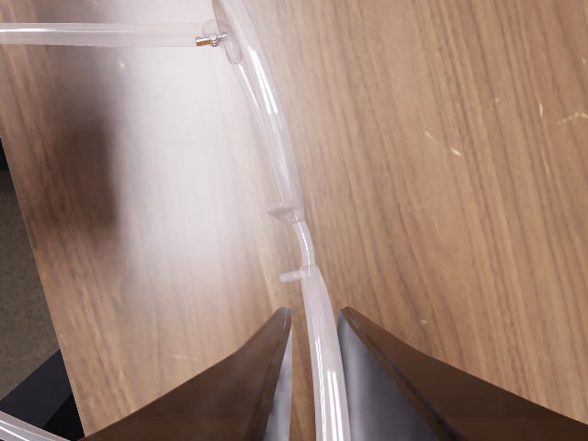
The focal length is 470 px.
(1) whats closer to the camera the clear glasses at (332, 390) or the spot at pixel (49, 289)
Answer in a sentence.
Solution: From the camera's viewpoint, the closer of the clear glasses at (332, 390) and the spot at pixel (49, 289) is the clear glasses at (332, 390).
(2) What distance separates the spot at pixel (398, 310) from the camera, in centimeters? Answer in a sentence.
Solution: The z-distance from the camera to the spot at pixel (398, 310) is 25.8 cm.
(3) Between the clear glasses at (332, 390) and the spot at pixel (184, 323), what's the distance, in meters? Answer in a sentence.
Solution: Taking depth into account, the clear glasses at (332, 390) and the spot at pixel (184, 323) are 0.175 m apart.
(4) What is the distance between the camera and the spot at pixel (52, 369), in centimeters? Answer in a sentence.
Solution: In camera coordinates, the spot at pixel (52, 369) has a depth of 90.4 cm.
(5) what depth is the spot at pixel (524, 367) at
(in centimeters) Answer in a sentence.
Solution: From where the picture was taken, the spot at pixel (524, 367) is about 26.9 cm away.
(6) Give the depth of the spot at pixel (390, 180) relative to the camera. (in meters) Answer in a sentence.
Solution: Relative to the camera, the spot at pixel (390, 180) sits at a depth of 0.253 m.
